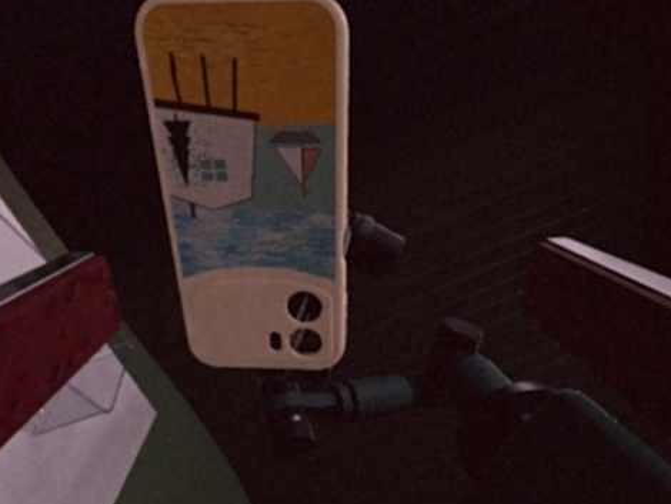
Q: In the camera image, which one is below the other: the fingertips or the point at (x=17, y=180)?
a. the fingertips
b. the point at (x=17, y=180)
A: a. the fingertips
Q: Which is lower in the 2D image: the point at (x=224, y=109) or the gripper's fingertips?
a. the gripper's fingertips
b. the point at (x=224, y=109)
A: a. the gripper's fingertips
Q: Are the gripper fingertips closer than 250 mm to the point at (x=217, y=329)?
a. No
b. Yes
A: b. Yes
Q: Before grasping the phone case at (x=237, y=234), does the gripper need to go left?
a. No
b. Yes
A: b. Yes
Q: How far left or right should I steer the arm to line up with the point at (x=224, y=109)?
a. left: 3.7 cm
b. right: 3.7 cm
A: a. left: 3.7 cm
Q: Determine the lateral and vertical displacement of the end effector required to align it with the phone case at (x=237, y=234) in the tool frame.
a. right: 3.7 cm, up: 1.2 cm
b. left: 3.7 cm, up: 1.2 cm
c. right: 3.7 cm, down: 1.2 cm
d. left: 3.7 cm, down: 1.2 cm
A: d. left: 3.7 cm, down: 1.2 cm
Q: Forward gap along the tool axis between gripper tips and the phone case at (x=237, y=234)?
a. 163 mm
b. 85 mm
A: b. 85 mm
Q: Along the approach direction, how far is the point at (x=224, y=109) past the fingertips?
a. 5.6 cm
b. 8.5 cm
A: b. 8.5 cm
